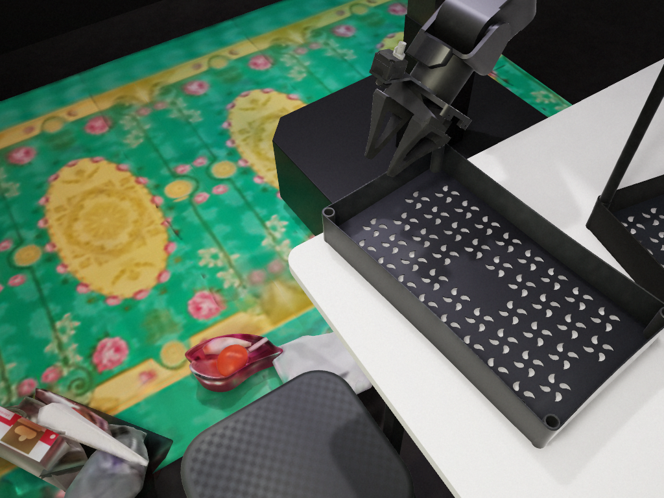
<question>How far is the black perforated tray near [506, 211] from where the picture was taken?</question>
<answer>722 millimetres</answer>
<question>Camera distance of the white folded paper near [87, 432]?</question>
<answer>1156 millimetres</answer>
<question>Distance between point [34, 404] and the dark red container near [233, 358] please</question>
<answer>443 millimetres</answer>
